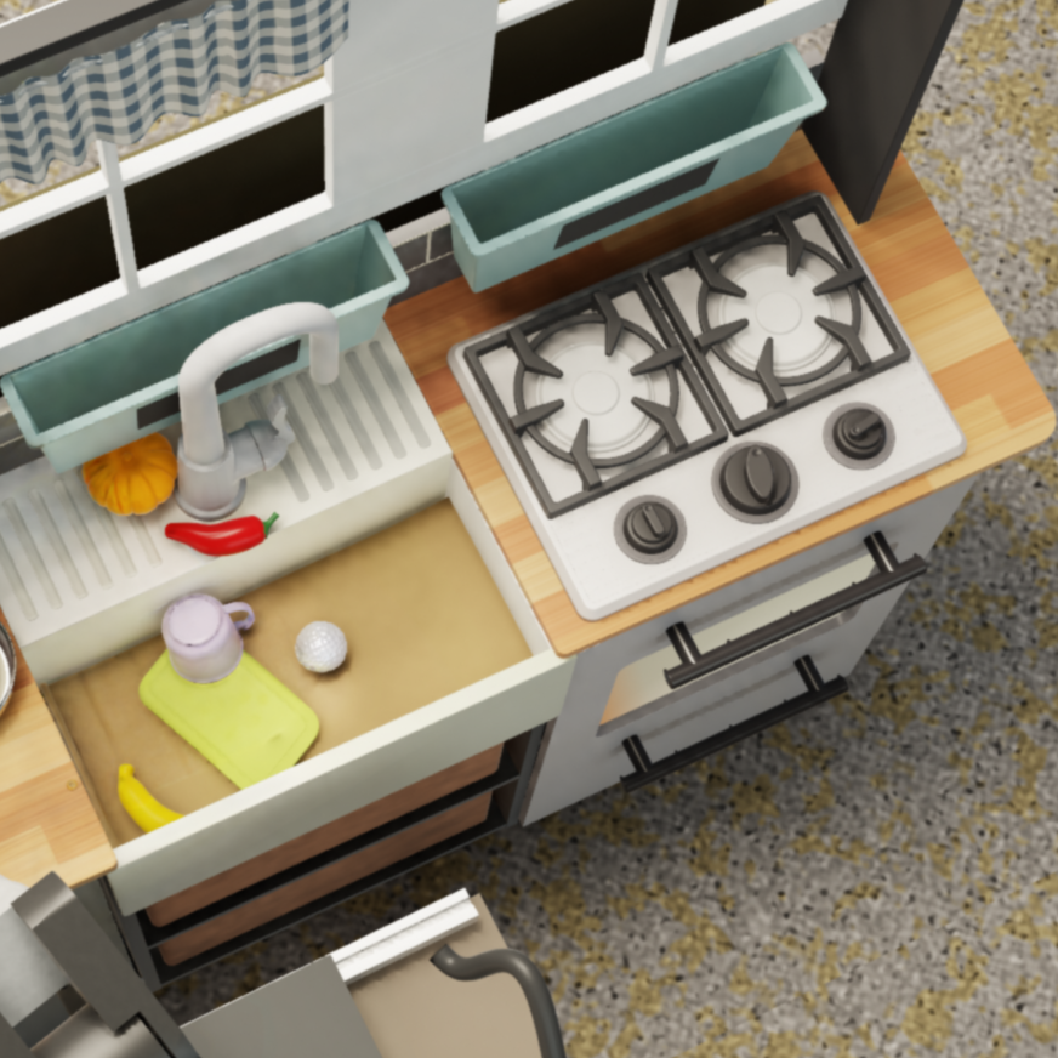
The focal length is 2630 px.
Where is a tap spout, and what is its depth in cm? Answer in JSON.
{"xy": [199, 399], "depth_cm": 160.0}
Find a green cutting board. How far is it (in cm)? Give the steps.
Location: (245, 710)
Endpoints: (194, 748), (264, 668)
Size in pixels = √((264 − 194)² + (748 − 668)²) = 106 px
Physical size ≈ 7.4 cm
Distance = focal length × physical size / size in pixels = 2630 × 7.4 / 106 = 183.6 cm
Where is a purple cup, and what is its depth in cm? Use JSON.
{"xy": [192, 646], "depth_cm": 177.9}
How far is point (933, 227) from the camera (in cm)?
183.9
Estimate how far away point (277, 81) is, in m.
2.46
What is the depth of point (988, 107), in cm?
246.2
